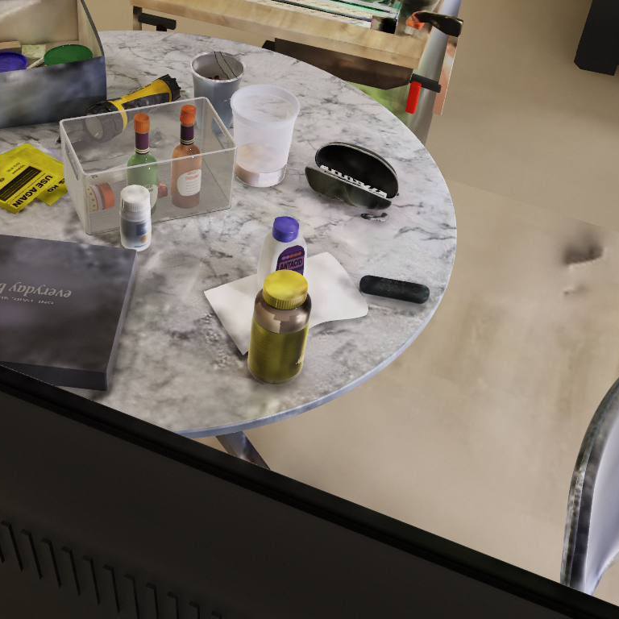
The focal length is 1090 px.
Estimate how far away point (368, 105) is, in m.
2.068
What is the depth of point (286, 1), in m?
2.188
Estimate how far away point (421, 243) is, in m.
1.786
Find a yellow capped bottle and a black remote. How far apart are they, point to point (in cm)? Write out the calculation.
Yellow capped bottle: pixel (266, 349), depth ≈ 148.4 cm
Black remote: pixel (379, 286), depth ≈ 167.9 cm
Difference across the image ≈ 19.6 cm
Depth difference = 167.9 − 148.4 = 19.5 cm
Straight-line distance = √(difference across the image² + depth difference²) = √(19.6² + 19.5²) = 27.6 cm
